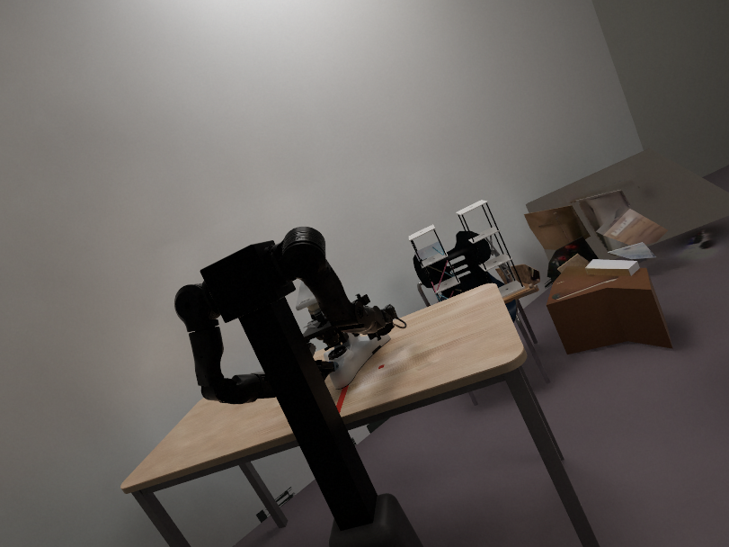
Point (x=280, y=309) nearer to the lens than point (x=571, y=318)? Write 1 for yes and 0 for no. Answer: 1
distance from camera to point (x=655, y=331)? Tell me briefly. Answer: I'd say 1.98 metres.
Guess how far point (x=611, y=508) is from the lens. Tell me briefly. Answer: About 1.37 metres from the camera.
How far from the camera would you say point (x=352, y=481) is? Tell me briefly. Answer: I'd estimate 0.96 metres.
